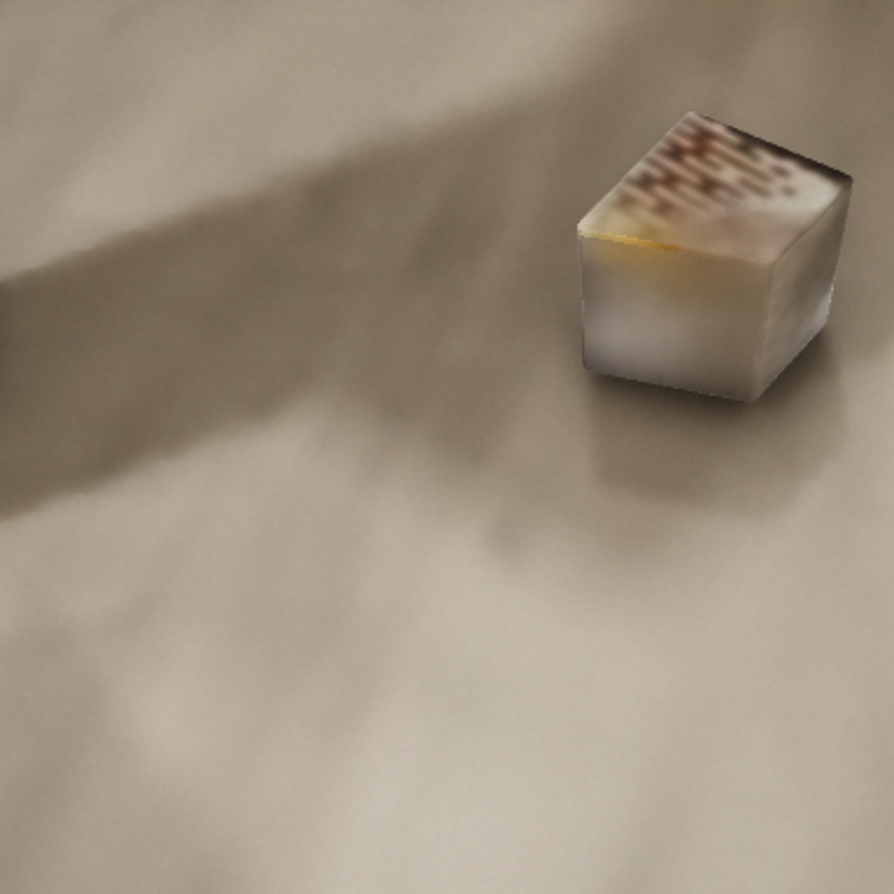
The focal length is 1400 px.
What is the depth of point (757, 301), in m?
0.245
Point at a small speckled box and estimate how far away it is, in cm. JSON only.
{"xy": [708, 273], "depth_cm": 24.2}
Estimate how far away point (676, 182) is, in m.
0.246
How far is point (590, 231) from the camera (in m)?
0.241
